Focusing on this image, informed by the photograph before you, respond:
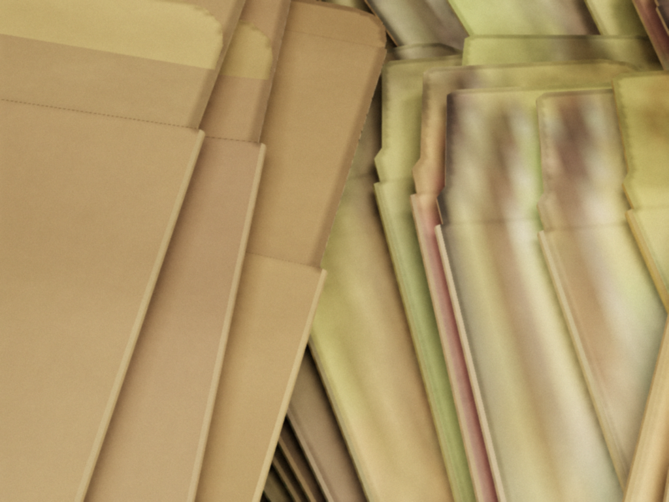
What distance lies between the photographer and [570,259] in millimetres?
254

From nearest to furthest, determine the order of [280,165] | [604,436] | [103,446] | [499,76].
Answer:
[103,446]
[604,436]
[280,165]
[499,76]

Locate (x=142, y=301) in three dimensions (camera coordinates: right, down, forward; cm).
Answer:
(-4.1, 1.1, 22.1)

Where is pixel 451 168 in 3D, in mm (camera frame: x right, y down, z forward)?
(31, -22, 277)

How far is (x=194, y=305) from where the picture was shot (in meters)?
0.227

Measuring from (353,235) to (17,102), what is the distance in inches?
3.71

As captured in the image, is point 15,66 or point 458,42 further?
point 458,42

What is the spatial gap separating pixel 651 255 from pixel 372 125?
0.096 meters

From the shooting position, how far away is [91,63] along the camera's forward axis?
0.268m

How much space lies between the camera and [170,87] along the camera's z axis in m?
0.263

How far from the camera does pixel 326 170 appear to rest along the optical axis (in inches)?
10.24

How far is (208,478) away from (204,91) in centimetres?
10.3

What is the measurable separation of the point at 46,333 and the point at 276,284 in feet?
0.172

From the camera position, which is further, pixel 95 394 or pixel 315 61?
pixel 315 61

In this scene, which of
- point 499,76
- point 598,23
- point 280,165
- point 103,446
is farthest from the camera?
point 598,23

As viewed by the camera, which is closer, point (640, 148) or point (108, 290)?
point (108, 290)

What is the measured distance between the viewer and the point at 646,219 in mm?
258

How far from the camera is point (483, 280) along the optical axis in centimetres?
25.4

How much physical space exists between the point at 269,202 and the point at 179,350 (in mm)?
50

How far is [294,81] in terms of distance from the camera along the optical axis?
0.281 metres

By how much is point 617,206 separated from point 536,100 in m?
0.042

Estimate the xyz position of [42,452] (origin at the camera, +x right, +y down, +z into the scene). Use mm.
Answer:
(-56, 39, 199)

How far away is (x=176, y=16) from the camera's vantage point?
0.281 m
